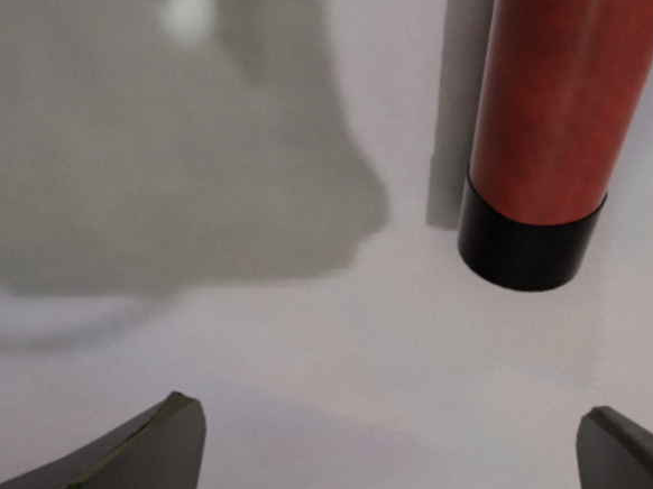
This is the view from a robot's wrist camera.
- Whether the surface at [566, 66] is to the gripper's right.
- yep
- How far must the fingertips go to be at the red leg @ [561, 70]?
- 3 in
- How far are the tips of the gripper jaws from the surface at [642, 90]?
- 3 in
- what's the forward distance to the surface at [566, 66] from the fingertips along the gripper's pointing direction
- 2 in
